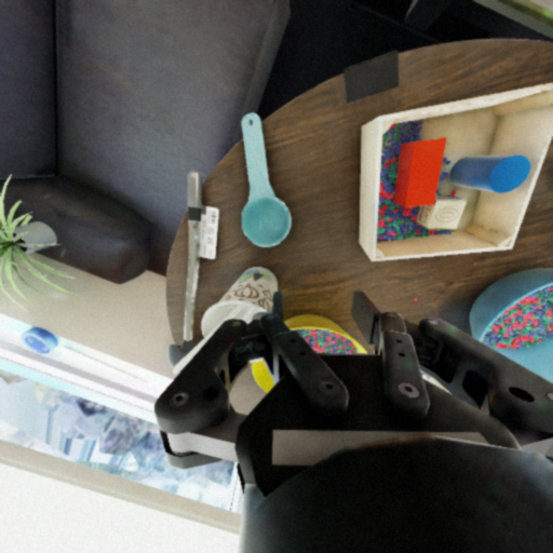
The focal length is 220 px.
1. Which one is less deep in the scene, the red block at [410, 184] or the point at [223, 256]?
The red block at [410, 184].
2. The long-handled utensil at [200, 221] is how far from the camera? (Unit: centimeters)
29.2 centimeters.
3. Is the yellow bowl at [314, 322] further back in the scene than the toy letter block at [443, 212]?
Yes.
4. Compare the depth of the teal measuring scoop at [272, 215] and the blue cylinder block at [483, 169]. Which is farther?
The teal measuring scoop.
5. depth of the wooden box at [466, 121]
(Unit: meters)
0.218 meters.
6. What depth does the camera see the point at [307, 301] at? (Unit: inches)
13.6 inches.
